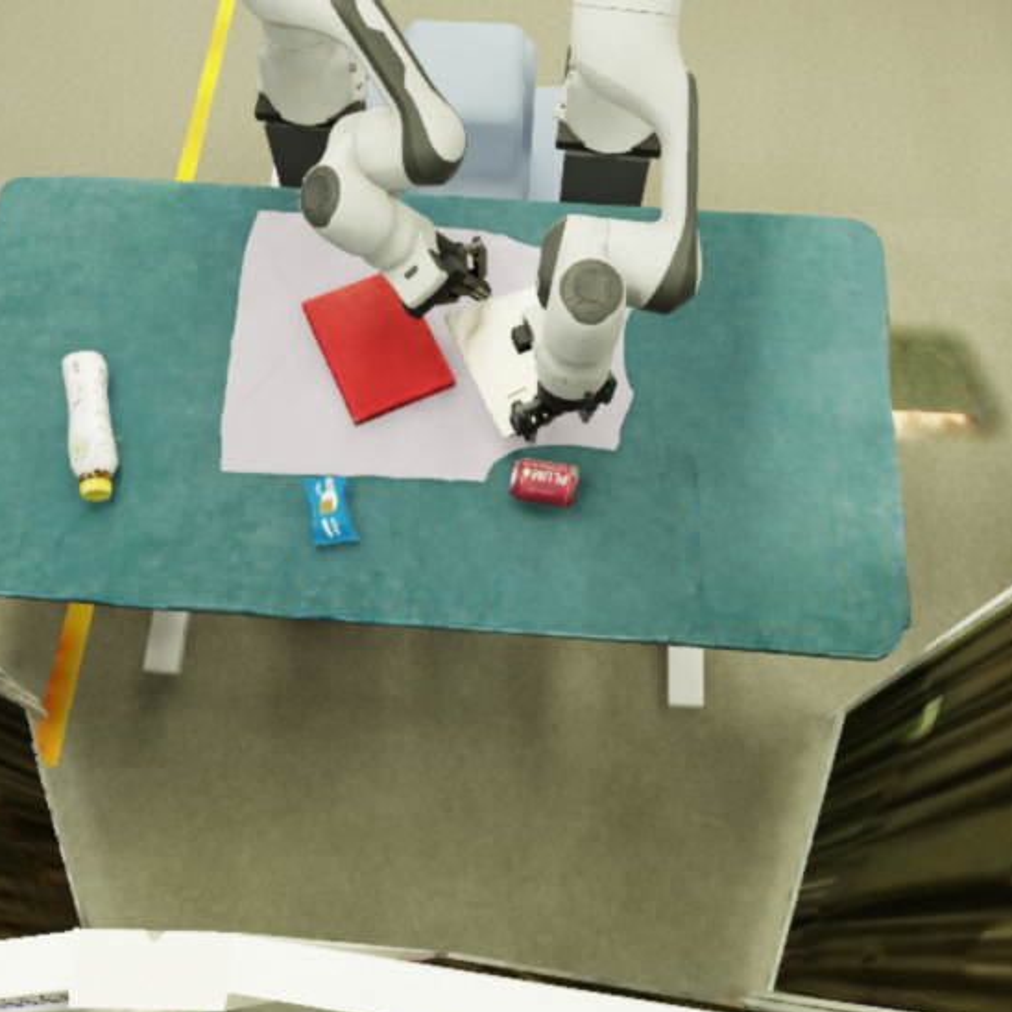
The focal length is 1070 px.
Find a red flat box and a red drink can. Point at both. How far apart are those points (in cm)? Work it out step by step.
Red flat box: pixel (368, 318), depth ≈ 161.4 cm
Red drink can: pixel (534, 473), depth ≈ 147.1 cm
Offset across the image ≈ 34.1 cm
Depth offset = 161.4 - 147.1 = 14.3 cm
Straight-line distance = √(offset across the image² + depth offset²) = √(34.1² + 14.3²) = 37.0 cm
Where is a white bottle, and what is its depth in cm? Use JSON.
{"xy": [82, 438], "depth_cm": 149.9}
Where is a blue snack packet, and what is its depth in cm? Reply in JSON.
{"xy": [322, 503], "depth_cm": 148.8}
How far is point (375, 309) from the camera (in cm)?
162.0
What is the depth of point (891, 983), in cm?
131.0
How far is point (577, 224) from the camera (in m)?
1.197
